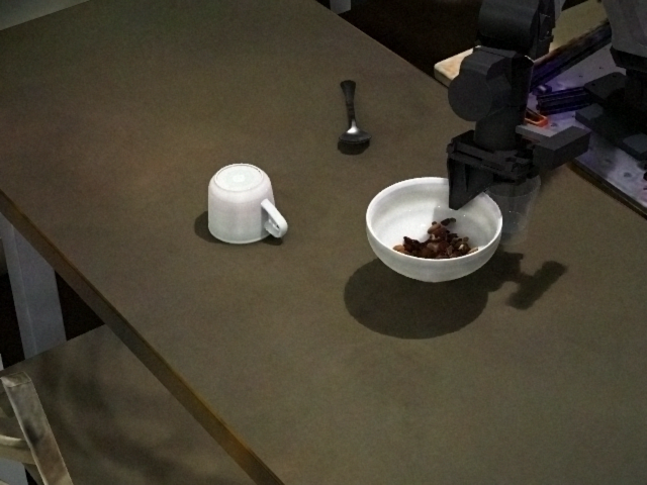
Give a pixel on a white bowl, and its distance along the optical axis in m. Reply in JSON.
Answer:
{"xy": [394, 203], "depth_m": 2.050}

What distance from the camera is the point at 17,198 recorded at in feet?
7.38

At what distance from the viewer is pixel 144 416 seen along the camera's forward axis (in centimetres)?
233.1

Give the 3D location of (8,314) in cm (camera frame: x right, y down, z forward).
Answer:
(-66.6, 15.3, 353.0)

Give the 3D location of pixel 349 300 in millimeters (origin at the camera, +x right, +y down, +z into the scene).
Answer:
(31, 71, 2039)

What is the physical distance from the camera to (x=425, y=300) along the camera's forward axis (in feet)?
6.67

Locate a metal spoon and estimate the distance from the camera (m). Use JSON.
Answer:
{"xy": [353, 135], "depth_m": 2.333}

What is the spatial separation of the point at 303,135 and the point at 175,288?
375mm

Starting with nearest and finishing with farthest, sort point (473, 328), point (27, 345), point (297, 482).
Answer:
point (297, 482)
point (473, 328)
point (27, 345)

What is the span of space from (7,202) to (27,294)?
1.835 ft

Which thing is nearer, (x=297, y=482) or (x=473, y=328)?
(x=297, y=482)

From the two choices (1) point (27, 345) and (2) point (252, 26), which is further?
(1) point (27, 345)

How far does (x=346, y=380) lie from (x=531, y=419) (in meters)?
0.22

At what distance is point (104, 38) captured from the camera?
259.3cm

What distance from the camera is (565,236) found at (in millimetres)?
2126

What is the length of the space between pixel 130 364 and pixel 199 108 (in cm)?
38.4

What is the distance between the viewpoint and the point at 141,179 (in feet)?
7.46

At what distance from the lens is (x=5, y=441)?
6.498ft

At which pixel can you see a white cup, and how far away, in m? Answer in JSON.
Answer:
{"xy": [234, 222], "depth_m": 2.125}

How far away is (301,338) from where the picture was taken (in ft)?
6.51
